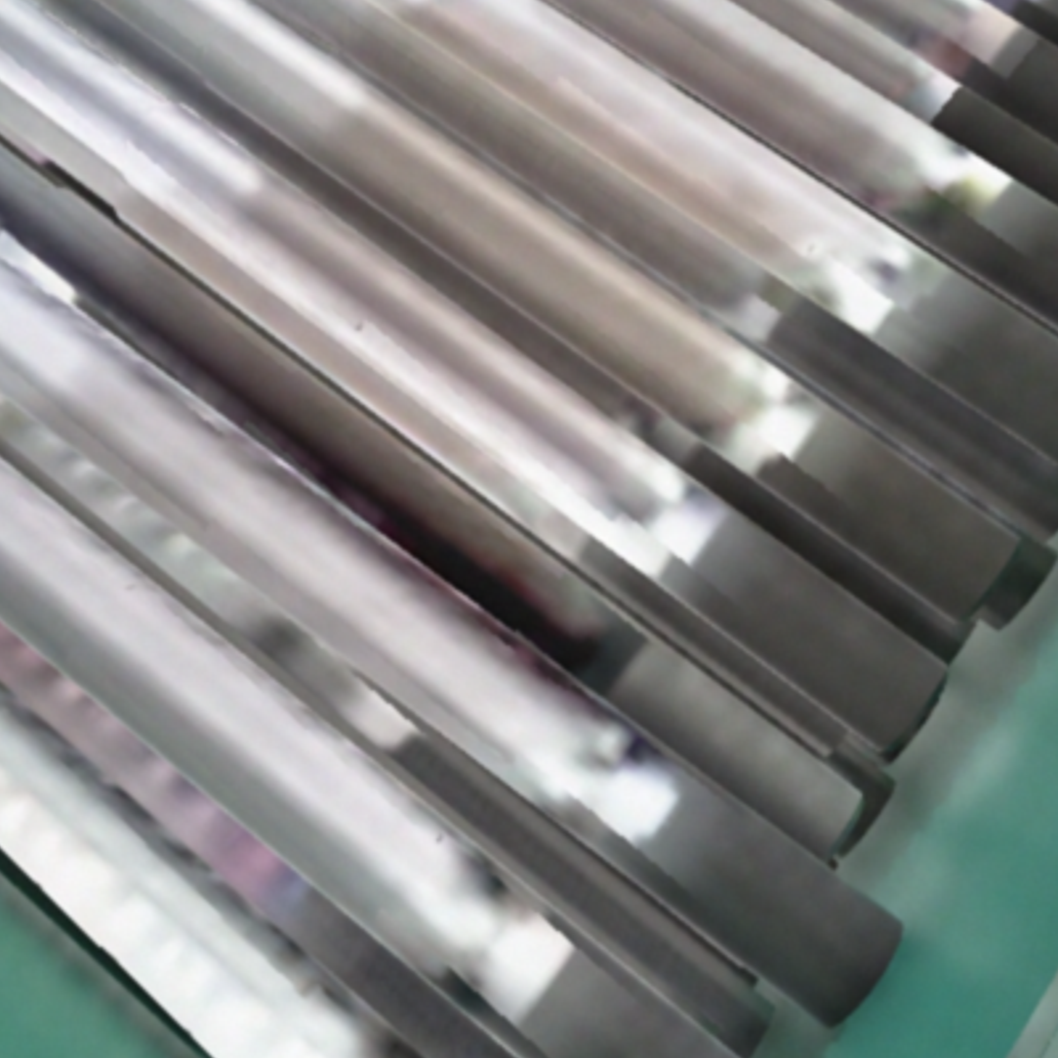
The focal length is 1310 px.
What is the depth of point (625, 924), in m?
0.13
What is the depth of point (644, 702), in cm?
12.1
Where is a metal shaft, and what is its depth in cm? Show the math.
Position in the image: (210, 186)
Edges: (396, 386), (457, 304)
Span in the image = √((457 - 396)² + (386 - 304)²) = 102 px
True span ≈ 1.1 cm
Distance from the camera = focal length · true span / span in the image = 1310 · 1.1 / 102 = 14.1 cm
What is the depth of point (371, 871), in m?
0.10
